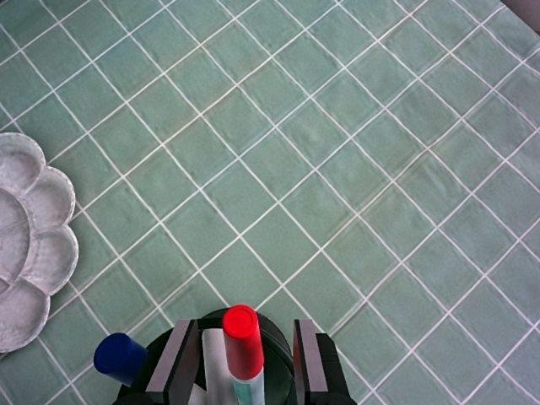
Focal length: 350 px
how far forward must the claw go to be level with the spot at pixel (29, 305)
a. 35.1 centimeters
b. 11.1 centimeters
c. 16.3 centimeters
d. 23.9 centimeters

b.

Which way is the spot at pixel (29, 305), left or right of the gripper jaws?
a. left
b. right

a.

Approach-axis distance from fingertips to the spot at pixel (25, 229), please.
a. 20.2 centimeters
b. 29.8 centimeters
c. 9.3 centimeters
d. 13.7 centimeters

d.

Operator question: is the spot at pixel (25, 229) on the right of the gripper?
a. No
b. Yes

a.

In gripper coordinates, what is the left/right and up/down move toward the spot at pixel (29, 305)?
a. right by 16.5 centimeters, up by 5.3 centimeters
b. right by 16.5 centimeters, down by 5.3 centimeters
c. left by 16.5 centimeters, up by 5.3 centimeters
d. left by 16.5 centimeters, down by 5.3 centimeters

d.

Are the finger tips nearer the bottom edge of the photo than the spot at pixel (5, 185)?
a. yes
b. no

a.

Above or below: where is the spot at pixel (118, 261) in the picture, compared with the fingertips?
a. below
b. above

b.

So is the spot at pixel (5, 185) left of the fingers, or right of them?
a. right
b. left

b.

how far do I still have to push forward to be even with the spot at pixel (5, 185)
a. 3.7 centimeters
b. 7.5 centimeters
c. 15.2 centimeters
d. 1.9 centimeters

c.

